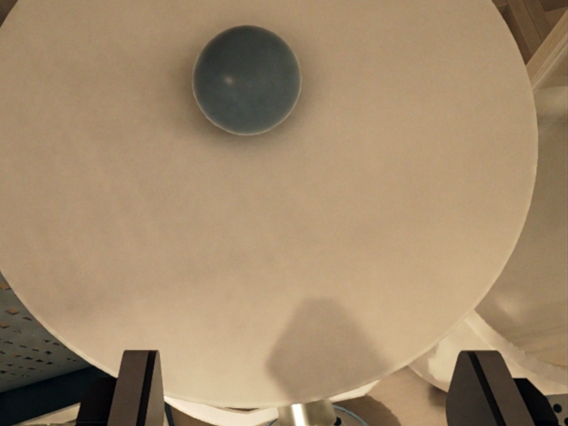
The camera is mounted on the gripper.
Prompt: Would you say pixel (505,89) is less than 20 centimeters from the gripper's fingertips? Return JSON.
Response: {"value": true}

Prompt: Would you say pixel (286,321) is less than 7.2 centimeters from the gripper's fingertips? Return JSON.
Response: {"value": true}

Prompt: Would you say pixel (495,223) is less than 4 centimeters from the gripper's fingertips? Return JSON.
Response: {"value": false}

